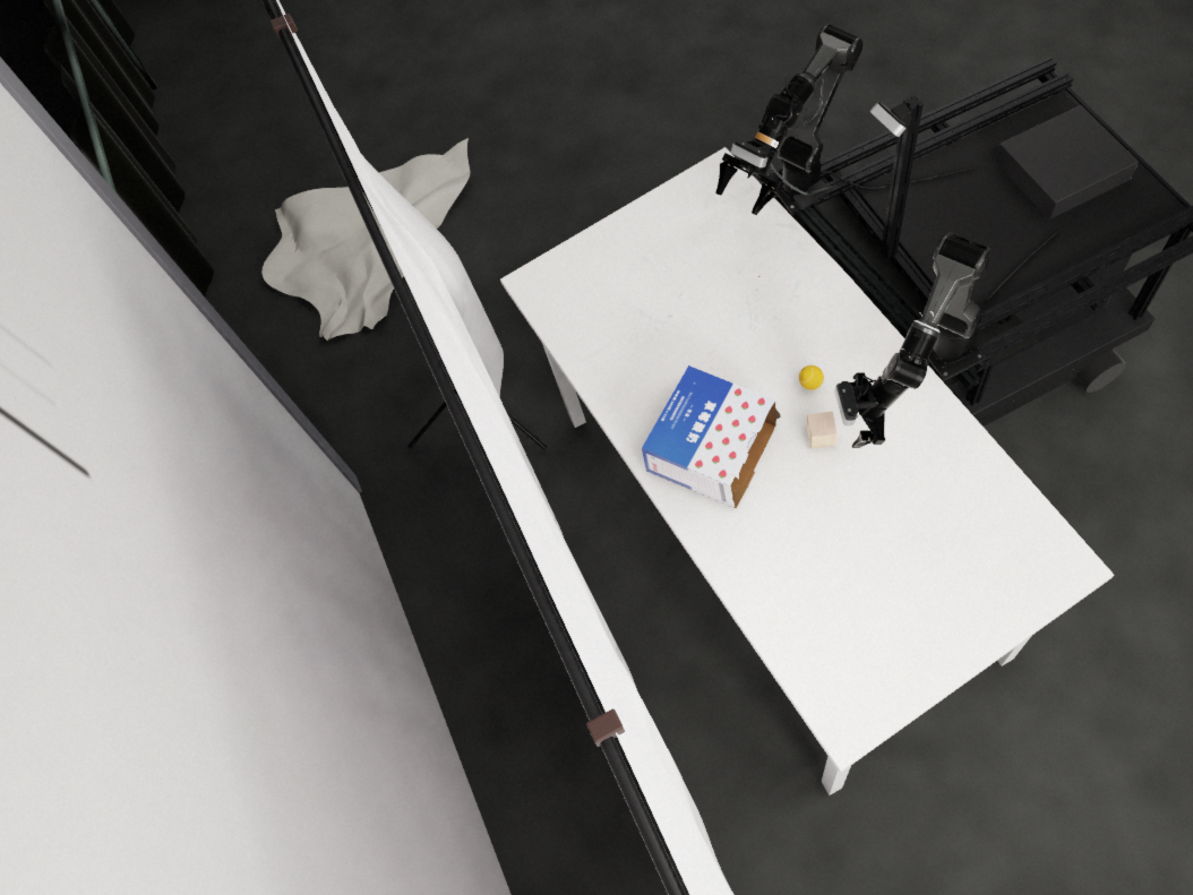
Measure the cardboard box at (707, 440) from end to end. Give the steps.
Real span: about 25.2 cm
Edges: (687, 488), (732, 383)
Span in pixels = sqrt((732 - 687)^2 + (488 - 383)^2) = 114 px
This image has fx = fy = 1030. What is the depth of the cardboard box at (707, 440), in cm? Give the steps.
Depth = focal length * real span / span in pixels = 1030 * 25.2 / 114 = 227.7 cm
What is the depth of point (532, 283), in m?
2.615
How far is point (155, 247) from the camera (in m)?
2.136
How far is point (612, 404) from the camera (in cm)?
242.0
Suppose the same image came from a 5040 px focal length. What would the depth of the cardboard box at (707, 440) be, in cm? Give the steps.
Depth = focal length * real span / span in pixels = 5040 * 25.2 / 114 = 1114.1 cm
